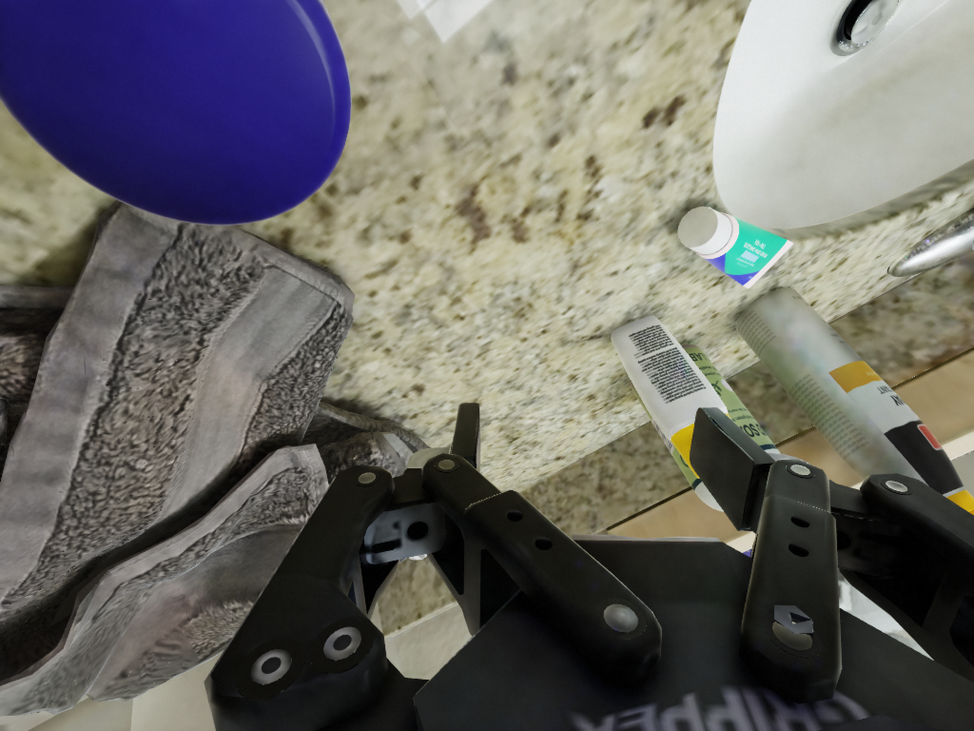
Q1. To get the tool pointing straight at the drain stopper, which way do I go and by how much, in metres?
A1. right by 0.26, then up by 0.20

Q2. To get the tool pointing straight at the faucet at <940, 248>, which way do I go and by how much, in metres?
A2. right by 0.33, then up by 0.03

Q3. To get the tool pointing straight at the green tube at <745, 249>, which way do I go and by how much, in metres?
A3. right by 0.12, then up by 0.04

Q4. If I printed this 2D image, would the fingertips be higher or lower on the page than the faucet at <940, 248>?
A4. lower

